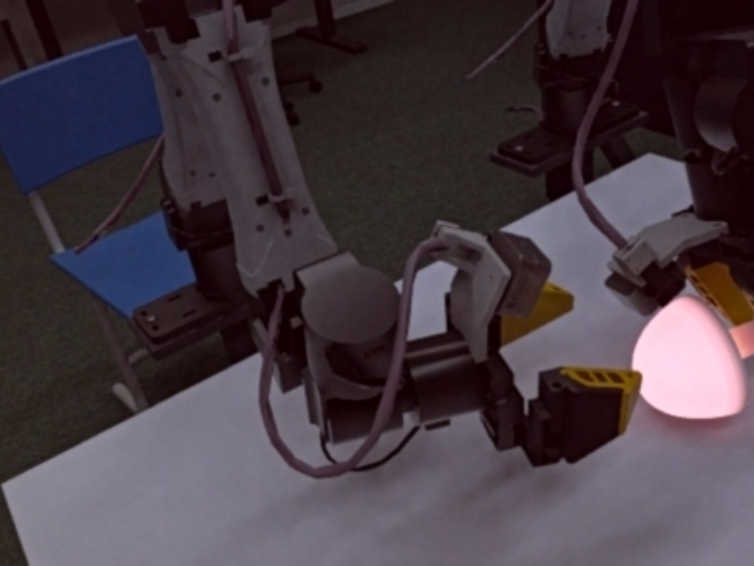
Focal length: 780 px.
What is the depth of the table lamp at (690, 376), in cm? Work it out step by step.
Physical size ≈ 7.8 cm
Endpoints: (673, 414), (719, 317)
Apparent size = sqrt((719 - 673)^2 + (414 - 317)^2) = 107 px
Distance = focal length * physical size / apparent size = 780 * 7.8 / 107 = 56.9 cm
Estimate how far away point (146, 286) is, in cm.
137.3
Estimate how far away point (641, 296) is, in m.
0.533
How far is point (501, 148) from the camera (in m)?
0.997
